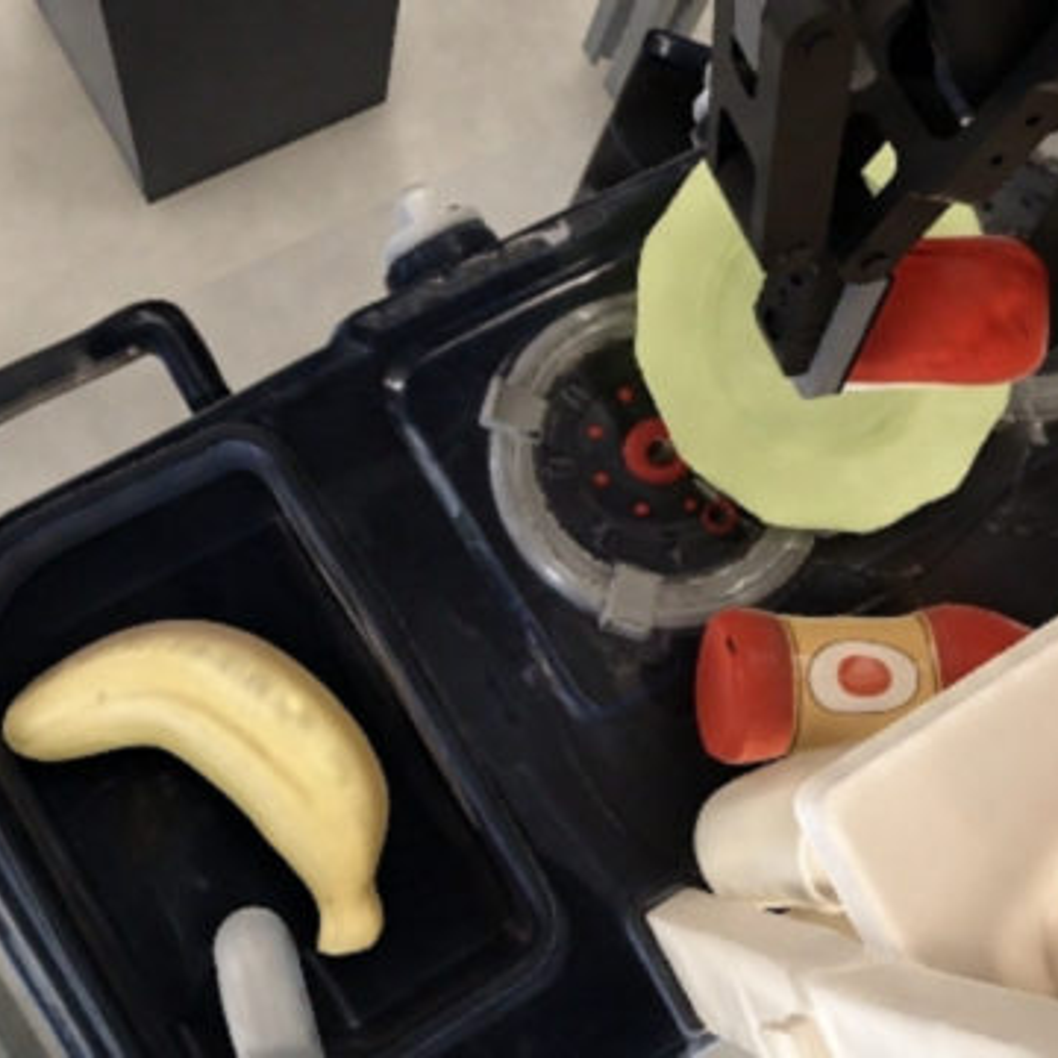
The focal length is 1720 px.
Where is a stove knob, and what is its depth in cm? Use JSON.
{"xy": [421, 221], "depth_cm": 41.4}
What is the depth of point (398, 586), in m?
0.395
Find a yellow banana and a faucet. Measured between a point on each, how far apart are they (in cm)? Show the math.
Yellow banana: at (274, 774), depth ~ 37.5 cm
Faucet: at (277, 1000), depth ~ 33.8 cm
Difference in the image plane ~ 4.1 cm
Depth difference = 37.5 - 33.8 = 3.7 cm
Total distance = sqrt(difference in the image plane**2 + depth difference**2) = sqrt(4.1**2 + 3.7**2) = 5.5 cm
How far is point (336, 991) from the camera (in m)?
0.401
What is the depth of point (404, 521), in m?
0.398
